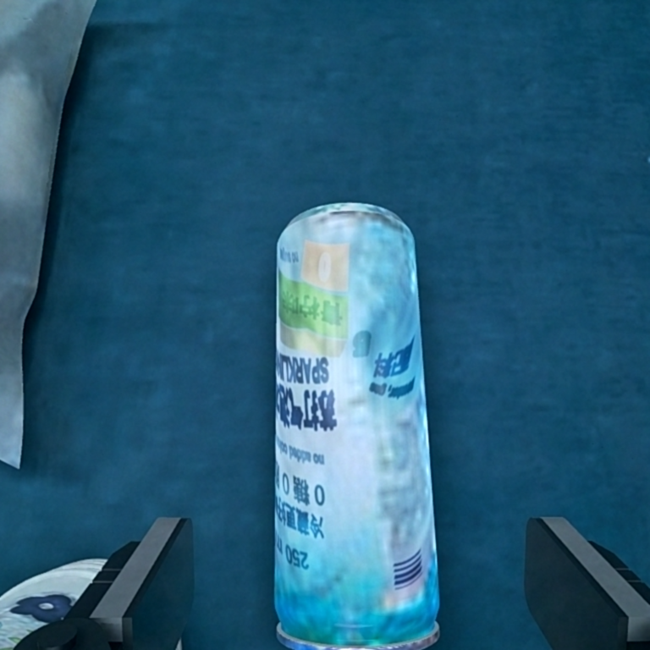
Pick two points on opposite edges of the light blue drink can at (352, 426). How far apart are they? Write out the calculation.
Real size ≈ 5.2 cm
Edges: (276, 426), (427, 426)
Size in pixels = 427 - 276 = 151 px
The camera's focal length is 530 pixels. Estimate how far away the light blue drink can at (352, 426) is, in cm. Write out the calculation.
Distance = focal length * real size / size in pixels = 530 * 5.2 / 151 = 18.3 cm
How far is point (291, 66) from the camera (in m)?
0.274
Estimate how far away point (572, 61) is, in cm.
27.5
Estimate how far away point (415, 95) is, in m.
0.269
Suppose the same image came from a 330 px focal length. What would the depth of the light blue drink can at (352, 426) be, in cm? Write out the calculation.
Distance = focal length * real size / size in pixels = 330 * 5.2 / 151 = 11.4 cm
